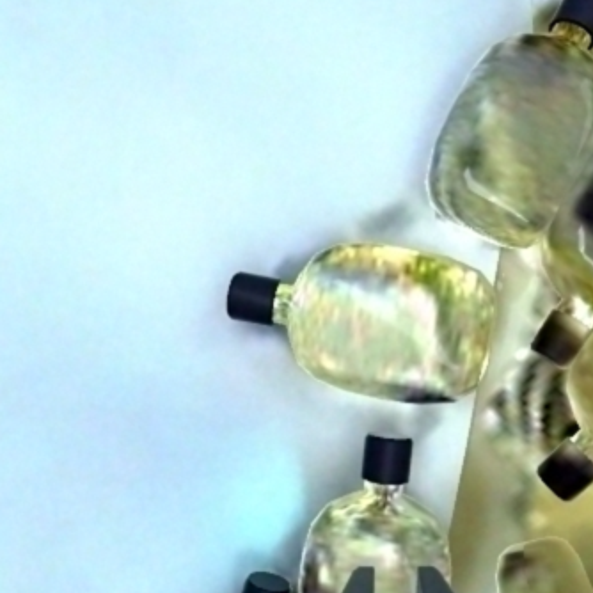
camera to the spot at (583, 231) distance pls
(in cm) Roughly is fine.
16 cm

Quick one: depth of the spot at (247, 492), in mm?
196 mm

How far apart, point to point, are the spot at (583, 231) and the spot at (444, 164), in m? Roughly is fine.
0.04 m

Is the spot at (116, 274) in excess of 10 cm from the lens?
Yes

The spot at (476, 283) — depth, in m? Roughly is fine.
0.17 m

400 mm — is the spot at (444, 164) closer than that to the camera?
Yes

